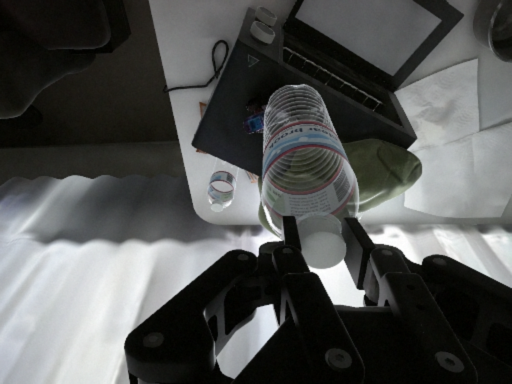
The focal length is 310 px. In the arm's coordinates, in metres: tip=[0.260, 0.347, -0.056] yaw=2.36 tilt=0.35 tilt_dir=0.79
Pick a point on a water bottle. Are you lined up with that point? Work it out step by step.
Water bottle: pixel (294, 179)
Spot straight below the gripper: (313, 215)
Error right in the picture: about -0.013 m
Error up in the picture: about 0.024 m
Picture right, in the arm's axes = (cos(yaw), sin(yaw)) = (cos(2.36), sin(2.36)) = (-0.710, 0.704)
Picture up, in the arm's axes = (-sin(yaw), cos(yaw)) = (-0.704, -0.710)
Move = error right * picture right + error up * picture up = -0.013 * (-0.710, 0.704) + 0.024 * (-0.704, -0.710) = (-0.008, -0.026) m
New position = tip + move = (0.260, 0.347) + (-0.008, -0.026) = (0.252, 0.321) m
Length of the move = sqrt((-0.008)^2 + (-0.026)^2) = 0.027 m
Lined up (within 0.02 m)? 0.027 >= 0.02, so no
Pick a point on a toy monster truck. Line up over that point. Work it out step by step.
Toy monster truck: pixel (256, 127)
Spot straight below the gripper: (313, 215)
Error right in the picture: about -0.041 m
Error up in the picture: about -0.100 m (measured parallel to the ground, though from here the point appears above the landing spot)
Picture right, in the arm's axes = (cos(yaw), sin(yaw)) = (cos(2.36), sin(2.36)) = (-0.710, 0.704)
Picture up, in the arm's axes = (-sin(yaw), cos(yaw)) = (-0.704, -0.710)
Move = error right * picture right + error up * picture up = -0.041 * (-0.710, 0.704) + (-0.100) * (-0.704, -0.710) = (0.100, 0.042) m
New position = tip + move = (0.260, 0.347) + (0.100, 0.042) = (0.360, 0.389) m
Length of the move = sqrt(0.100^2 + 0.042^2) = 0.108 m
Lined up already (within 0.02 m)? 0.108 >= 0.02, so no
